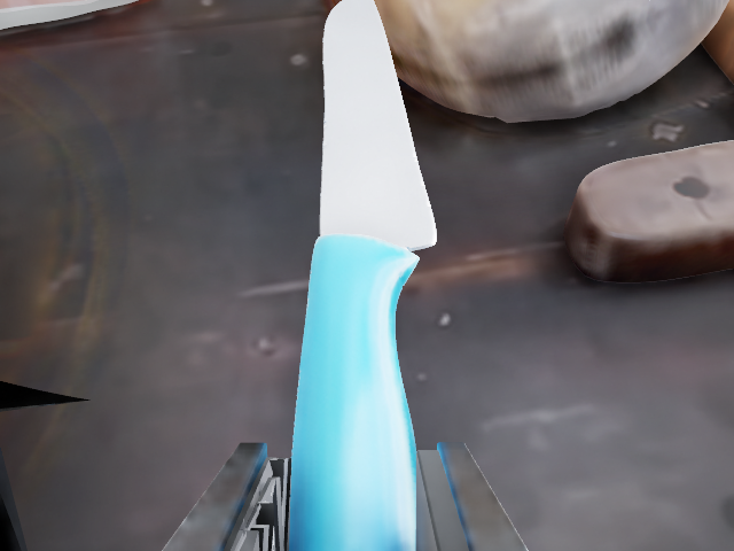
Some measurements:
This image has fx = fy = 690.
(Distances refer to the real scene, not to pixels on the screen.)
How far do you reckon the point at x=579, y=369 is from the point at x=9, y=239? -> 18.1 cm
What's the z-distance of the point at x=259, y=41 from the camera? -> 28.0 cm
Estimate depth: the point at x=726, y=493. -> 17.4 cm
